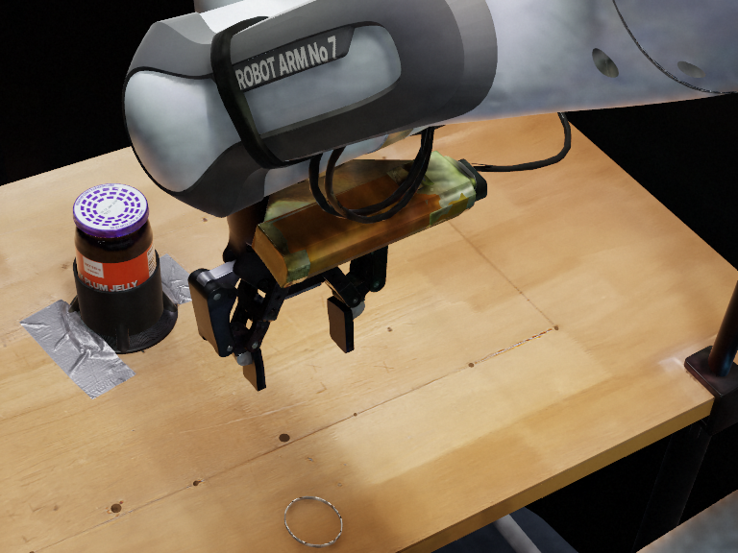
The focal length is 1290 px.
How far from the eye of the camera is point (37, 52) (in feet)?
5.308

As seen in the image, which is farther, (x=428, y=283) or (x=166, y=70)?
(x=428, y=283)

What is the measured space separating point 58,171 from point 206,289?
636 mm

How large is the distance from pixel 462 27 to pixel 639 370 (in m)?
0.814

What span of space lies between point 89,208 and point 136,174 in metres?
0.253

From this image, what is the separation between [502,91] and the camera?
479mm

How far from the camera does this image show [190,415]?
3.785 ft

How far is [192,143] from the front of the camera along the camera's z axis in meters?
0.599

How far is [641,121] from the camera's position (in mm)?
1523

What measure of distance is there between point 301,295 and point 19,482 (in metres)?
0.332

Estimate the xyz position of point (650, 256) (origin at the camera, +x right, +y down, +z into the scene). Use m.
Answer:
(0.293, -0.021, 1.344)

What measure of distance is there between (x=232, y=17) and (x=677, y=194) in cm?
100.7

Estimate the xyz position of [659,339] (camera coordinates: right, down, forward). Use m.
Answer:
(0.284, 0.061, 1.257)

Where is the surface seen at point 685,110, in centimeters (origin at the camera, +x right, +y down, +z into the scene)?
(35.9, -18.8, 146.2)

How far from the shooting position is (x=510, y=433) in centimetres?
116.0

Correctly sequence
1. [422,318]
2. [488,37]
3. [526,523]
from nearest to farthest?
[488,37] → [422,318] → [526,523]

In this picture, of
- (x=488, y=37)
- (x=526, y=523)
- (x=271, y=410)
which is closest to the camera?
(x=488, y=37)

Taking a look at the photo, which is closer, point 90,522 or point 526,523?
point 90,522

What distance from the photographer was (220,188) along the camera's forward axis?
24.02 inches

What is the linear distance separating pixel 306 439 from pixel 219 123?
59.9 centimetres

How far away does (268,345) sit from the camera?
122.1 cm

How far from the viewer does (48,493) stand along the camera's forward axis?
1.083m

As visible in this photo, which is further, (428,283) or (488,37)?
(428,283)
